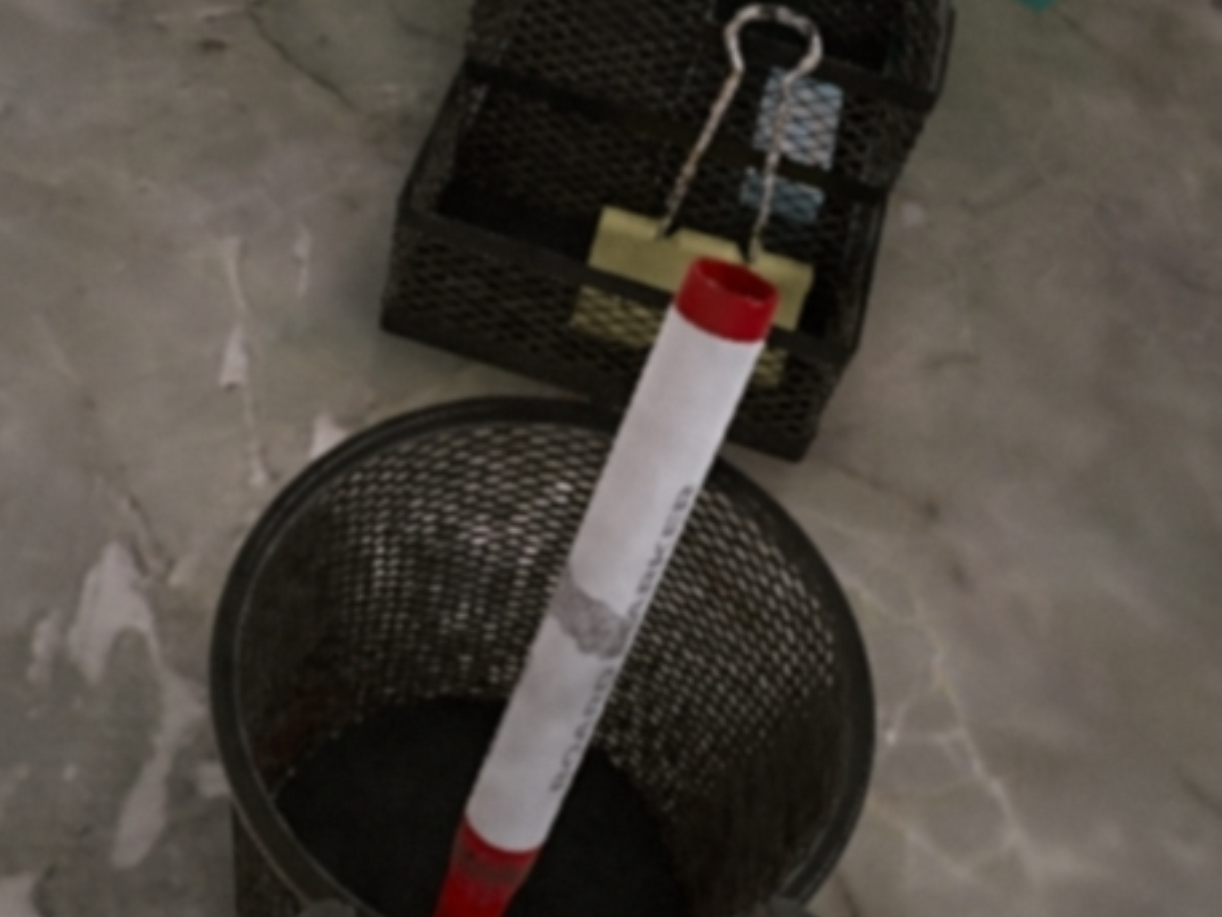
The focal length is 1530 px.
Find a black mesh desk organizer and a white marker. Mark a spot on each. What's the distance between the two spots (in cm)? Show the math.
Black mesh desk organizer: at (510, 205), depth ≈ 37.8 cm
White marker: at (564, 663), depth ≈ 22.9 cm
Difference in the image plane ≈ 10.1 cm
Depth difference = 37.8 - 22.9 = 14.9 cm
Straight-line distance = √(difference in the image plane² + depth difference²) = √(10.1² + 14.9²) = 18.0 cm
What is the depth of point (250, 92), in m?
0.389
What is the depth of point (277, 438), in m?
0.333
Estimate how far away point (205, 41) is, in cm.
39.6
